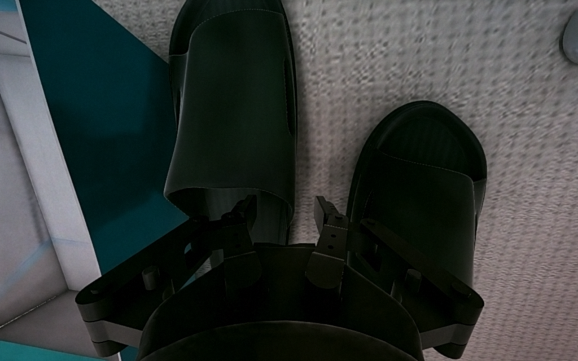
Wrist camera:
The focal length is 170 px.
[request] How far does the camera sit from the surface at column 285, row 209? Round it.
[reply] approx. 16 centimeters
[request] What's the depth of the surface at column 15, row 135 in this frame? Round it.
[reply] approx. 20 centimeters
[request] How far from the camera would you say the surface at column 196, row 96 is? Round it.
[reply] approx. 11 centimeters
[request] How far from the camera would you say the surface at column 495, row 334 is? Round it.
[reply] approx. 22 centimeters
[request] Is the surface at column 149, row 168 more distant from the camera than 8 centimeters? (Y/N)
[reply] Y
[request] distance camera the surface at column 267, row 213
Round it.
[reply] approx. 18 centimeters
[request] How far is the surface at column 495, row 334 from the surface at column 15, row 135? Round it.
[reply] approx. 62 centimeters
